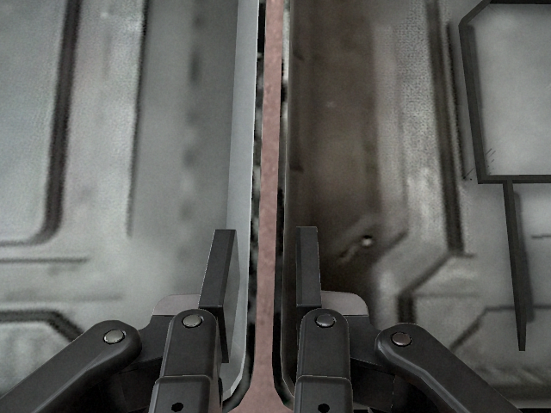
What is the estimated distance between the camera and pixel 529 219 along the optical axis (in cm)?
20.8

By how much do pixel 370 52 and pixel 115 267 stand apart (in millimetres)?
130

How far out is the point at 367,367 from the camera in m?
0.134

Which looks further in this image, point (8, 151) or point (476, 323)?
point (8, 151)

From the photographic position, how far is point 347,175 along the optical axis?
21.4cm

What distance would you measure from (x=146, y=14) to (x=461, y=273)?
0.533ft

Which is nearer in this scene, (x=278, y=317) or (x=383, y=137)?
(x=278, y=317)

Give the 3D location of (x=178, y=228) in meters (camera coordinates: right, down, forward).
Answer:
(-0.036, 0.008, 0.208)

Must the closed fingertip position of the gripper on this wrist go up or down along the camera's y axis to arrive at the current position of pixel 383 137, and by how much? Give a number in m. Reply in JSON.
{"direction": "up", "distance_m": 0.043}

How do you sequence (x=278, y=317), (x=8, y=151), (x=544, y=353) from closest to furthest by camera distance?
(x=278, y=317), (x=544, y=353), (x=8, y=151)

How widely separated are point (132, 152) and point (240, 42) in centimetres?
6.2

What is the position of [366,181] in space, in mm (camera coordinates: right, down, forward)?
(34, -9, 213)

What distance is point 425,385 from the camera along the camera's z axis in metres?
0.123

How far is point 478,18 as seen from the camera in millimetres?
233

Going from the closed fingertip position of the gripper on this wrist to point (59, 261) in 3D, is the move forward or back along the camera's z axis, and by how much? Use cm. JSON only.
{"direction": "forward", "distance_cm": 2.1}

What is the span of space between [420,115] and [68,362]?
0.156 m

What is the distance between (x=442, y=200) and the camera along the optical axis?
210mm

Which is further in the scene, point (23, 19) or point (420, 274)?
point (23, 19)

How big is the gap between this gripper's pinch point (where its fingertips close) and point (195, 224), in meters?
0.038

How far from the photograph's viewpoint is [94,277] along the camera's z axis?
0.204 meters

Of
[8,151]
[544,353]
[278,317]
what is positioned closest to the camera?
[278,317]

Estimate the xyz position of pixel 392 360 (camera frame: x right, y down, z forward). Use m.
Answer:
(0.027, 0.035, 0.128)

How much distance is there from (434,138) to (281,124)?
0.066 metres

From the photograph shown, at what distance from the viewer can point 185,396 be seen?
115 mm

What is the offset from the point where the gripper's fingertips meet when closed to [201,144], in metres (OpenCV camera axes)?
(-0.026, -0.040, 0.034)

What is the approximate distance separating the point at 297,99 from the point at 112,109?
0.073 meters

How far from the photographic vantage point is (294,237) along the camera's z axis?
200mm
